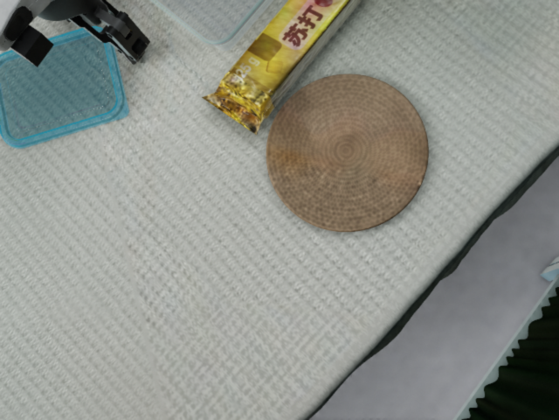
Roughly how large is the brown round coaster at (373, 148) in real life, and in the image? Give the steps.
True size ≈ 16.4 cm
Edges: (265, 152), (428, 152)
Size in the image = 428 − 265 = 163 px
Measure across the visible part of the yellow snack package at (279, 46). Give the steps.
True size ≈ 6.0 cm
Edges: (261, 32), (306, 68)
Size in the image = √((306 − 261)² + (68 − 32)²) = 58 px
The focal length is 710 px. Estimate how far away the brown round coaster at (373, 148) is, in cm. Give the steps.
Depth = focal length × true size / size in the image = 710 × 16.4 / 163 = 71.4 cm
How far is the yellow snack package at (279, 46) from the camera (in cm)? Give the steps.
Depth = focal length × true size / size in the image = 710 × 6.0 / 58 = 73.4 cm
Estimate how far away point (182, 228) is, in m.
0.737
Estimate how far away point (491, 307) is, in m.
1.379
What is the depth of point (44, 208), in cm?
76.0
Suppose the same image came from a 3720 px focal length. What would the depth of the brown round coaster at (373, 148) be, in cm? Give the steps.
Depth = focal length × true size / size in the image = 3720 × 16.4 / 163 = 374.3 cm
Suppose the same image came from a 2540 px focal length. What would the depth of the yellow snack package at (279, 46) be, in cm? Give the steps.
Depth = focal length × true size / size in the image = 2540 × 6.0 / 58 = 262.8 cm
